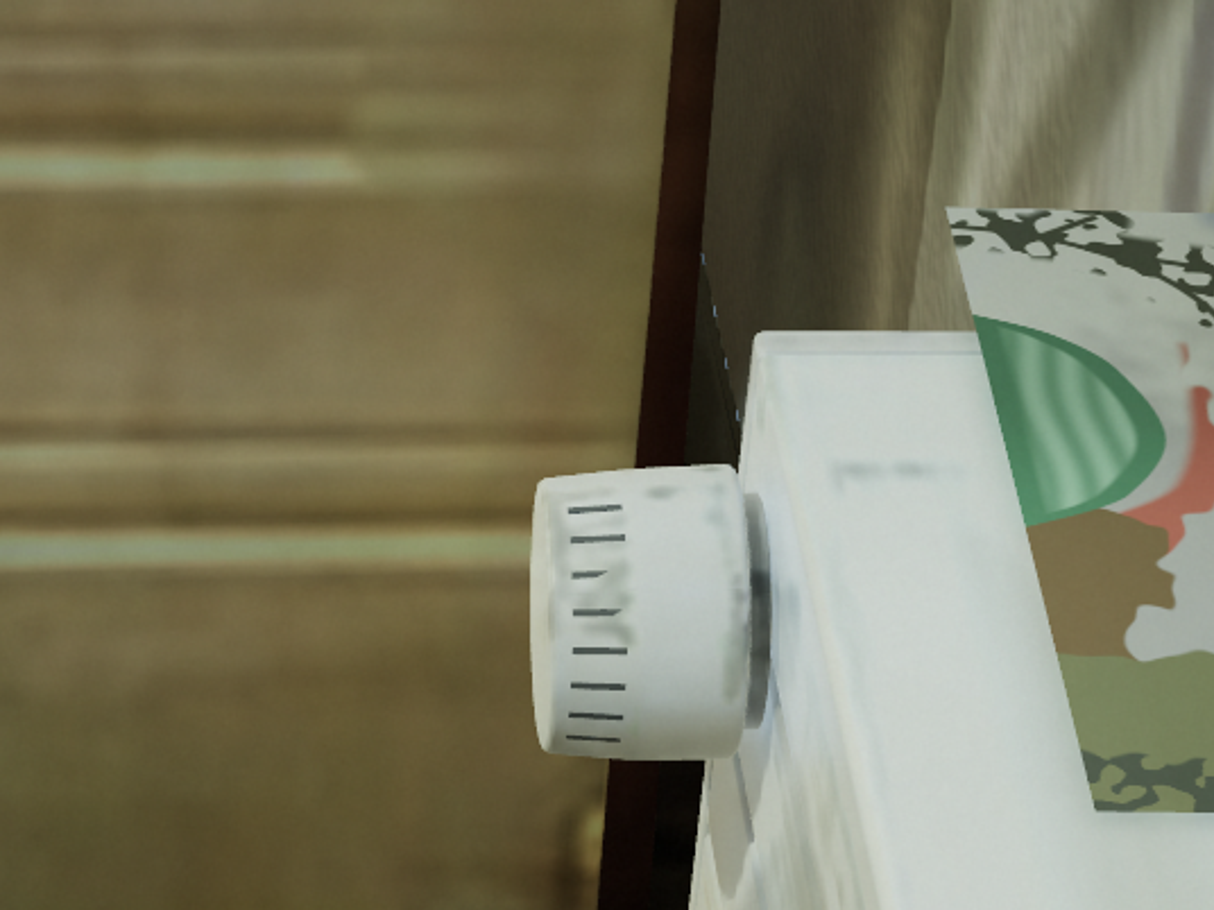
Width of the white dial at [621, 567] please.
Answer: 2.0 inches.
